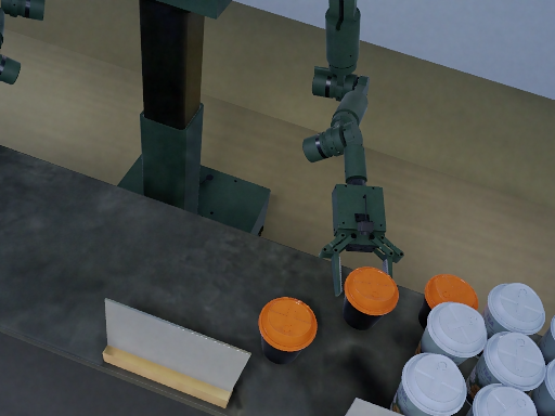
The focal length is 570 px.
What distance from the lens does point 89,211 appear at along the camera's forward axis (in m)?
1.08

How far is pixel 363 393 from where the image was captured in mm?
923

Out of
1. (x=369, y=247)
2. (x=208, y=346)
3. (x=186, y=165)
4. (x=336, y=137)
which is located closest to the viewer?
(x=208, y=346)

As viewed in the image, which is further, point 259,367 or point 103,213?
point 103,213

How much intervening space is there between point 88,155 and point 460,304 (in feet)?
7.08

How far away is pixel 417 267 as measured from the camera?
250.0 centimetres

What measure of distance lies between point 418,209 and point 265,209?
0.88 m

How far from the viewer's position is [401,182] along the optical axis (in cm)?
283.9

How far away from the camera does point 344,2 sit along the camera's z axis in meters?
1.19

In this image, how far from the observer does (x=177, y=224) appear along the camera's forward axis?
3.592ft

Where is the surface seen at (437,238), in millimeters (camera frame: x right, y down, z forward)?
(743, 143, 2626)

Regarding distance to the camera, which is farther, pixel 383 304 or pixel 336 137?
pixel 336 137

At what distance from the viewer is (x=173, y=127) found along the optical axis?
1599 millimetres

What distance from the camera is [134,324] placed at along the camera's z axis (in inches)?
32.25

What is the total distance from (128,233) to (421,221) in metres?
1.88

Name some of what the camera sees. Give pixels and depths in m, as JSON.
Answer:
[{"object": "black cup", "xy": [369, 321], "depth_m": 0.963}, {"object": "white sign", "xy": [147, 354], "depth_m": 0.864}]

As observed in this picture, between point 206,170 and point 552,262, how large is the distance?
5.437 ft

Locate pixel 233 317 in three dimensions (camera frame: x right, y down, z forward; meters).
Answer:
(-0.076, 0.191, 0.980)
